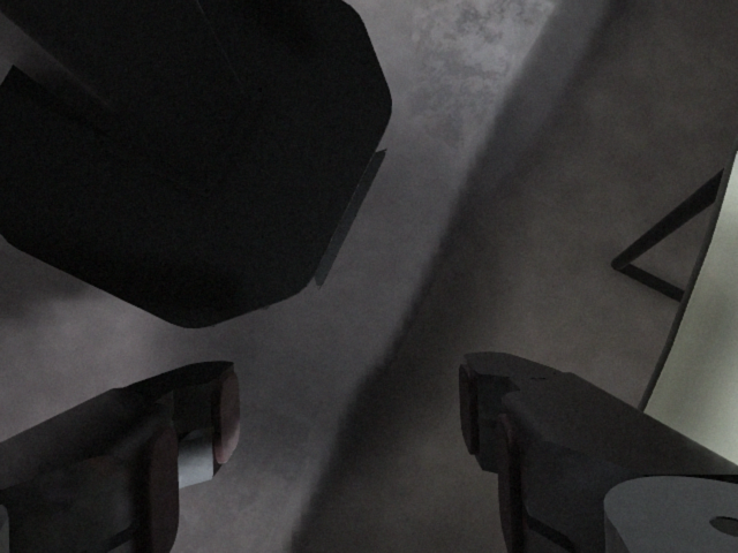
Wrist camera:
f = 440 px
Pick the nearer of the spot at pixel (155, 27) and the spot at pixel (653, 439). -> The spot at pixel (653, 439) is closer to the camera.
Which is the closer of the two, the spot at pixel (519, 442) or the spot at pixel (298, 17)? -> It's the spot at pixel (519, 442).
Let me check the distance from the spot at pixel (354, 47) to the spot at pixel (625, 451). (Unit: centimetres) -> About 66.8 cm.
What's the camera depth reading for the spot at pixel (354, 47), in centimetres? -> Roughly 63.7 cm from the viewpoint.
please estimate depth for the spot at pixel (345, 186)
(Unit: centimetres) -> The depth is 61.4 cm.
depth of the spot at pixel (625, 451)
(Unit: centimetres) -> The camera is 7.8 cm from the spot at pixel (625, 451).
